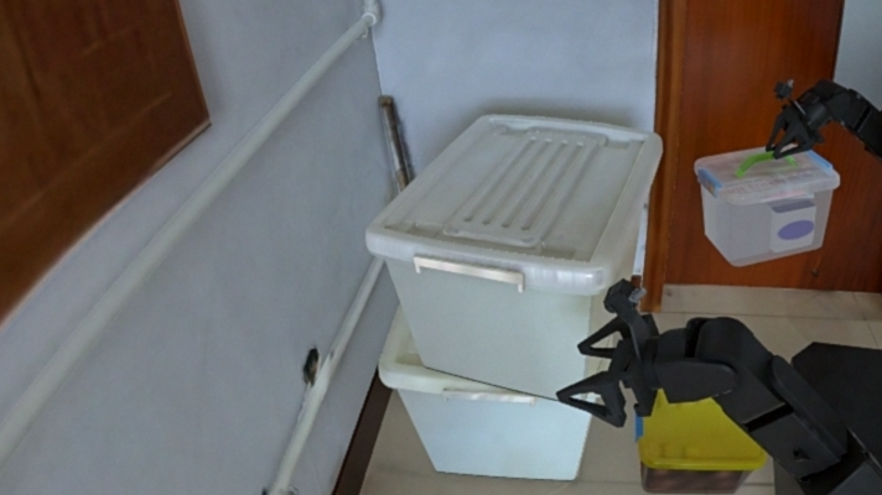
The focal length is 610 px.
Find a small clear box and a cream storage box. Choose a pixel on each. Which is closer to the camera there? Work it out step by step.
Small clear box: pixel (747, 245), depth: about 109.9 cm
Cream storage box: pixel (491, 446), depth: about 126.1 cm
Depths: 109.9 < 126.1
Closer: small clear box
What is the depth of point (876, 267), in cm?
165.8
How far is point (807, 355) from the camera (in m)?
1.239
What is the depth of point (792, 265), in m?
1.714
